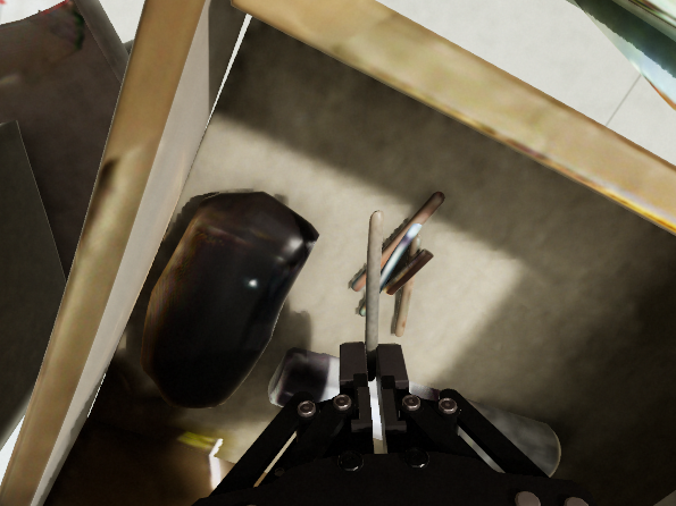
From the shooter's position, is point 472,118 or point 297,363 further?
point 297,363

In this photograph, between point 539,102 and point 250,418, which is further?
point 250,418

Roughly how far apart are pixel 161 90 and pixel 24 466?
0.346 ft

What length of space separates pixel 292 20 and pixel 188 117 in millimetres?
47

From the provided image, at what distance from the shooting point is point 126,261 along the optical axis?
12.0cm

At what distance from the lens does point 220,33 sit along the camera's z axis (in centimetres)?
12.3

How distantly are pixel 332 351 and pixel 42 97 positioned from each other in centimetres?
27.0

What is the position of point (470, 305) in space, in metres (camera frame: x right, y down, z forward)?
(0.055, 0.022, 0.222)

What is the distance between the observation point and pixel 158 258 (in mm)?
210

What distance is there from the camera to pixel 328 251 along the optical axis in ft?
0.687

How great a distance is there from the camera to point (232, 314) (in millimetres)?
191

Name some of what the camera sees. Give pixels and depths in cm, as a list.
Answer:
- short dark rod (399, 281): 20.5 cm
- black case (236, 260): 18.5 cm
- small rod (432, 203): 19.4 cm

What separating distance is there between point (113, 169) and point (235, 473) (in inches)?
3.03

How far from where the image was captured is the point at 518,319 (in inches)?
8.89

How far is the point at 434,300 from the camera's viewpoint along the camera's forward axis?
0.724 feet

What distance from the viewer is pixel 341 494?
0.398ft

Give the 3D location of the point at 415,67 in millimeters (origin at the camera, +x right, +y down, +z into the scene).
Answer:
(13, -32, 90)

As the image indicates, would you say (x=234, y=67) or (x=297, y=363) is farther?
(x=297, y=363)
